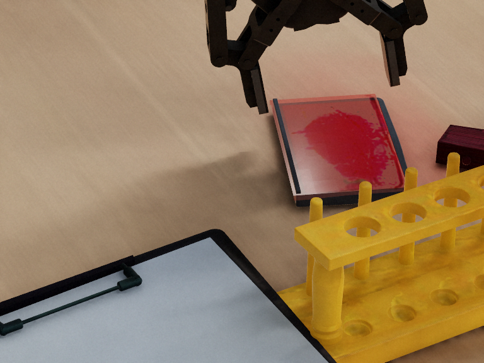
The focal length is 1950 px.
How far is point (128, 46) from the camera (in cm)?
147.9
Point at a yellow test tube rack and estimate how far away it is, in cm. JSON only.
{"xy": [421, 311], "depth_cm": 117.1}
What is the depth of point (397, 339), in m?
1.151
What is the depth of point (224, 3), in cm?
127.9
